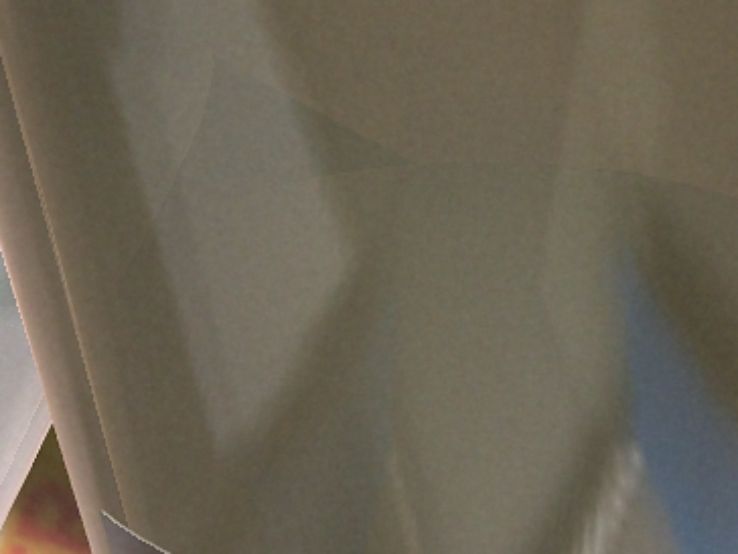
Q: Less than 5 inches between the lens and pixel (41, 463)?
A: no
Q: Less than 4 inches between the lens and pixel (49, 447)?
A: no
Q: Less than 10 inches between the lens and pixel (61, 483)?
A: yes
